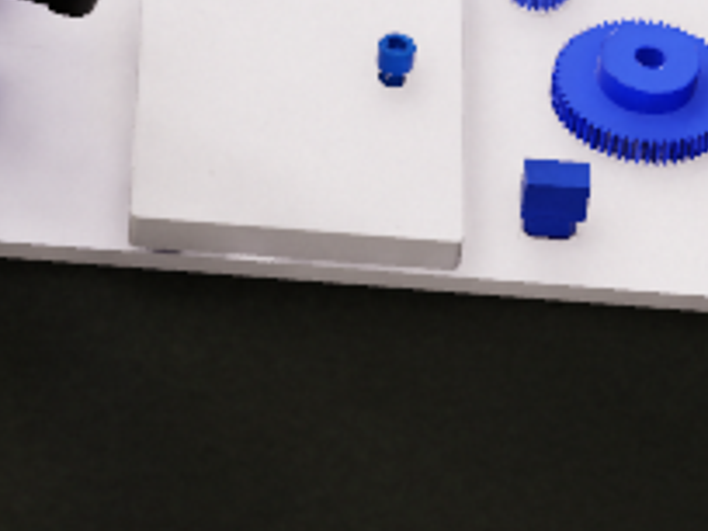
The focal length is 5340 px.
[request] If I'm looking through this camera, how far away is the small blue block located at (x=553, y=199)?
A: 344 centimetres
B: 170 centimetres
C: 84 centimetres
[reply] B
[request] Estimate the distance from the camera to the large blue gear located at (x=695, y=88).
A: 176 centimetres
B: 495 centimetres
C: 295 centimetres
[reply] A
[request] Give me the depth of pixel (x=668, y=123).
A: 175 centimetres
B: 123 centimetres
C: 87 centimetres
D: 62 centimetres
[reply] A
